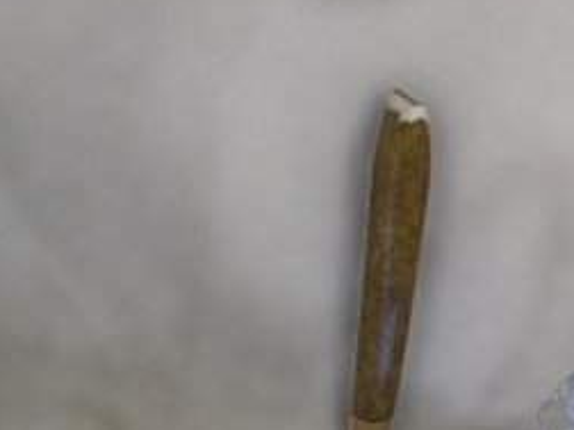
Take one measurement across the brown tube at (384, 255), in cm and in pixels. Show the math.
Real span ≈ 1.3 cm
Edges: (364, 253), (419, 260)
Span in pixels = √((419 − 364)² + (260 − 253)²) = 55 px
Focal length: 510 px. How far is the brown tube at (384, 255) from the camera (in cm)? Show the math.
Distance = focal length × real span ÷ span in pixels = 510 × 1.3 ÷ 55 = 12.1 cm
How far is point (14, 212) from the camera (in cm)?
13.1
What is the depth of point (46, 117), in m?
0.120
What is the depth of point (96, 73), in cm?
11.6
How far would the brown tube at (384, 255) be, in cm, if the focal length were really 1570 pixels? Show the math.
Distance = focal length × real span ÷ span in pixels = 1570 × 1.3 ÷ 55 = 37.1 cm
